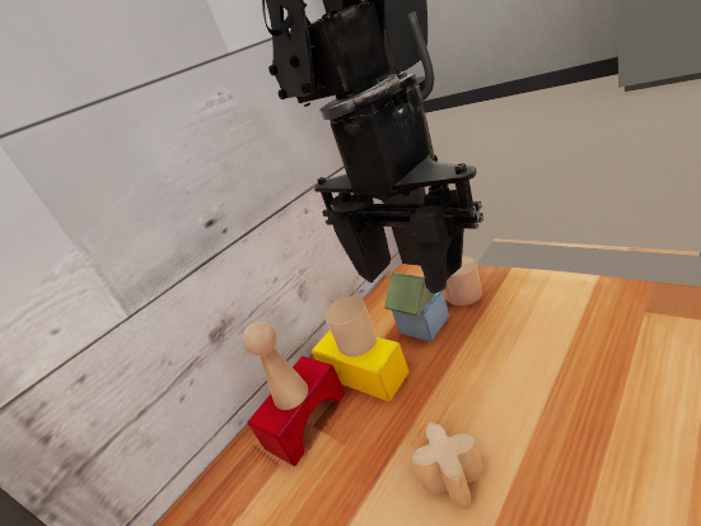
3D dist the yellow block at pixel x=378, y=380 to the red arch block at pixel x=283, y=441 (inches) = 3
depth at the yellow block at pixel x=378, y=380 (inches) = 10
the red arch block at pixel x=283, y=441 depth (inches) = 9
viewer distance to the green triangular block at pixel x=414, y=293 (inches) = 11
